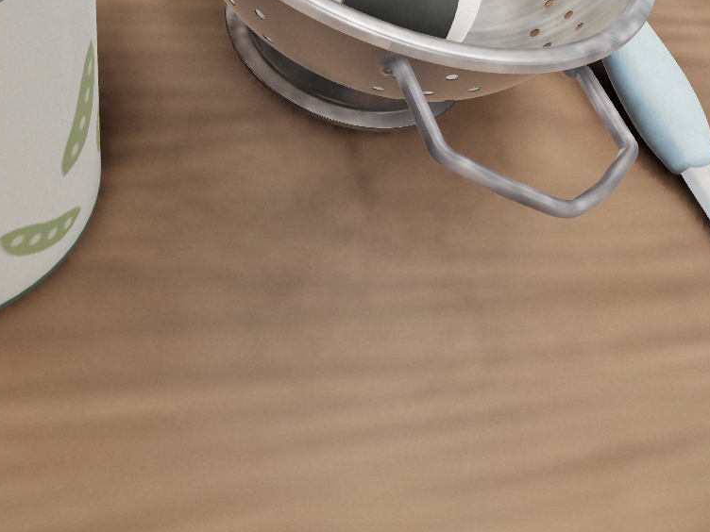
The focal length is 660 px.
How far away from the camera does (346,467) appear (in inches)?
4.02

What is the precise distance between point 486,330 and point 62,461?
0.074 metres

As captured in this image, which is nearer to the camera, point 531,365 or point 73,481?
point 73,481

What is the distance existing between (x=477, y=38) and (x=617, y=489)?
9.6 cm

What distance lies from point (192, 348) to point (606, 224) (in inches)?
3.65

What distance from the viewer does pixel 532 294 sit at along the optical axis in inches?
5.13

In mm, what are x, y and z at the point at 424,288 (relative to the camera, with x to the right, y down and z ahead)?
(13, 4, 124)

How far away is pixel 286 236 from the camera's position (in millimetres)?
120

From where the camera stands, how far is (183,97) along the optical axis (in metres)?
0.130

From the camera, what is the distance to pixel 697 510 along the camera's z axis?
117 millimetres

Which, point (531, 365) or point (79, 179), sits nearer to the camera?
point (79, 179)

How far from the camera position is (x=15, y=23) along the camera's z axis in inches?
2.47

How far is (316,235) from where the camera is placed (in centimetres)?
12.2

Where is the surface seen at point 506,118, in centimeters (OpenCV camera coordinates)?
(3.4, -3.4, 15.5)

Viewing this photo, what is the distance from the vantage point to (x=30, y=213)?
86mm

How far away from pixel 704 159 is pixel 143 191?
0.406ft

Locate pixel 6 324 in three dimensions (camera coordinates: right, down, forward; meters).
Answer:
(-0.053, 0.009, 0.097)

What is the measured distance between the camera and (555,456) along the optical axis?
114 millimetres

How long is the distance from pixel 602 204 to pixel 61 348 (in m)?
0.114

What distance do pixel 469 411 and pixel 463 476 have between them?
11 mm
